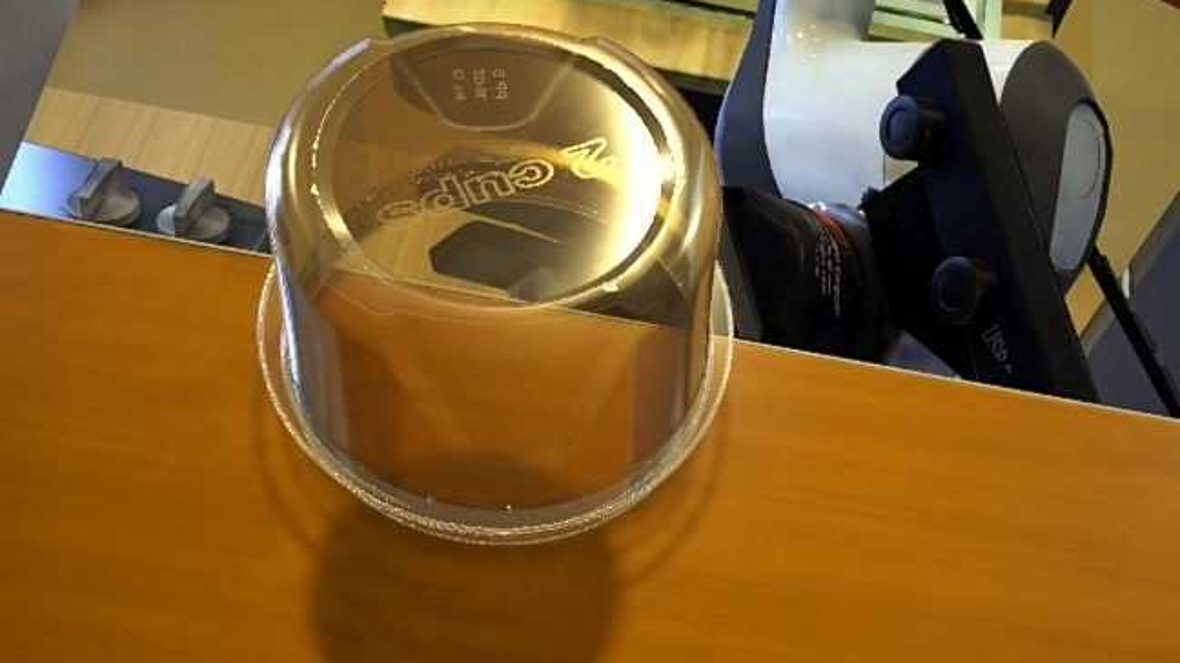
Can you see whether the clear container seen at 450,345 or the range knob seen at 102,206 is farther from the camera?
The range knob

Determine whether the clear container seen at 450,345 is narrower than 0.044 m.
No

